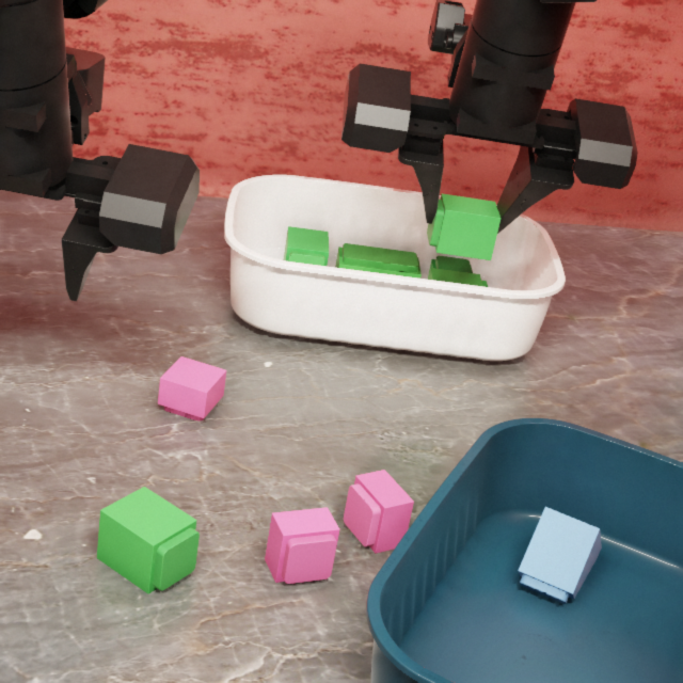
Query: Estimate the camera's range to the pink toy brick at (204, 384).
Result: 79.0 centimetres
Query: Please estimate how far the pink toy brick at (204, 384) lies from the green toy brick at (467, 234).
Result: 21.1 centimetres
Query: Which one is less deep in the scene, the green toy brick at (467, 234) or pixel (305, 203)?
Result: the green toy brick at (467, 234)
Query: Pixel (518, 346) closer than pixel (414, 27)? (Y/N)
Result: Y
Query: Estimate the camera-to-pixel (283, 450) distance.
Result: 78.3 centimetres
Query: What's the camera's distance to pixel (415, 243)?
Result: 102.0 centimetres
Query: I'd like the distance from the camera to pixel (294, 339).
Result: 90.7 centimetres
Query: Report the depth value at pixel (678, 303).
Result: 106.2 centimetres
